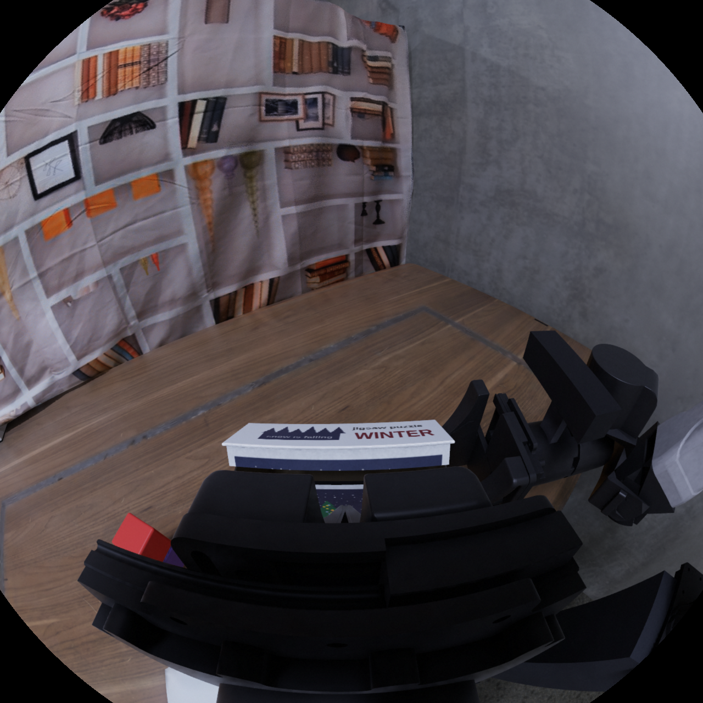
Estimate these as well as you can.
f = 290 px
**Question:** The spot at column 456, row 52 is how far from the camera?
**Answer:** 0.469 metres

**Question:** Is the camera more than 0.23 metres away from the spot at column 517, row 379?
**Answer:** Yep

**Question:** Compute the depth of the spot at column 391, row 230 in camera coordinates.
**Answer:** 0.881 metres

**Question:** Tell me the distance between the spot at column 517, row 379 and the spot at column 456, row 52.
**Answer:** 0.886 metres

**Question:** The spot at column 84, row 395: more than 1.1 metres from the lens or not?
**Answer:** Nope

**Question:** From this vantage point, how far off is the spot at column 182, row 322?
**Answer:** 0.599 metres

